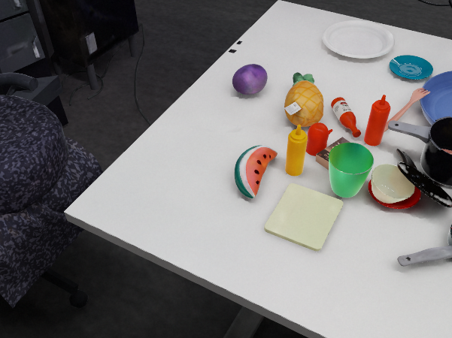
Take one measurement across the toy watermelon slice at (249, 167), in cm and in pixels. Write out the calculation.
Physical size ≈ 5.5 cm
Opposite edges: (236, 161), (263, 174)
Size in the image = sqrt((263 - 236)^2 + (174 - 161)^2) = 30 px
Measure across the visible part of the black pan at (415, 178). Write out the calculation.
Physical size ≈ 12.3 cm
Opposite edges: (401, 160), (449, 207)
Size in the image = sqrt((449 - 401)^2 + (207 - 160)^2) = 67 px
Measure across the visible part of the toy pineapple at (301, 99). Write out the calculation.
Physical size ≈ 7.6 cm
Opposite edges: (285, 98), (323, 101)
Size in the image = sqrt((323 - 285)^2 + (101 - 98)^2) = 38 px
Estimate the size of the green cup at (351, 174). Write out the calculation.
Physical size ≈ 9.8 cm
Opposite edges: (351, 142), (351, 196)
Size in the image = 196 - 142 = 54 px
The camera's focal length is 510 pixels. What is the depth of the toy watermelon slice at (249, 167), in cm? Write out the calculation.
Distance = focal length * physical size / size in the image = 510 * 5.5 / 30 = 93.5 cm
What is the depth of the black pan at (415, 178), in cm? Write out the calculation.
Distance = focal length * physical size / size in the image = 510 * 12.3 / 67 = 93.6 cm
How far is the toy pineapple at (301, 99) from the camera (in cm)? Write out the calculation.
Distance = focal length * physical size / size in the image = 510 * 7.6 / 38 = 102.0 cm
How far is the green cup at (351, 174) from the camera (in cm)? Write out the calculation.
Distance = focal length * physical size / size in the image = 510 * 9.8 / 54 = 92.6 cm
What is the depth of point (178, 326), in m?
1.614
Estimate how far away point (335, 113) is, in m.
1.085
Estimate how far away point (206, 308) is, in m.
1.653
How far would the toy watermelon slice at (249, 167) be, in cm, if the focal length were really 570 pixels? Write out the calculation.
Distance = focal length * physical size / size in the image = 570 * 5.5 / 30 = 104.5 cm
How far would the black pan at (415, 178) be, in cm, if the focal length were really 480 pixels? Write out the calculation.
Distance = focal length * physical size / size in the image = 480 * 12.3 / 67 = 88.1 cm
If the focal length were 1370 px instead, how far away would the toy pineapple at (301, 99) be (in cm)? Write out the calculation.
Distance = focal length * physical size / size in the image = 1370 * 7.6 / 38 = 274.0 cm
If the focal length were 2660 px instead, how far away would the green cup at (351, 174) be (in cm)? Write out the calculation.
Distance = focal length * physical size / size in the image = 2660 * 9.8 / 54 = 482.7 cm
